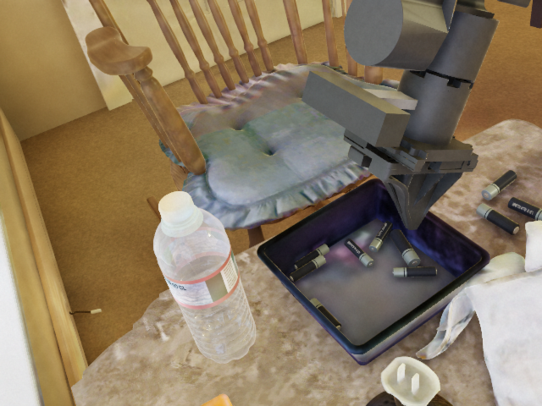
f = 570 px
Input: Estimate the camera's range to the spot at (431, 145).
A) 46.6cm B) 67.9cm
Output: A) 46.6cm
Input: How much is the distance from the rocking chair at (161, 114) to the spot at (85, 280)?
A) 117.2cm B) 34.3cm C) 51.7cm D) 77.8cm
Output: D) 77.8cm
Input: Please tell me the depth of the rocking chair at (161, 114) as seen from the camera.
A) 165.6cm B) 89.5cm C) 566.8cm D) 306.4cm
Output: B) 89.5cm
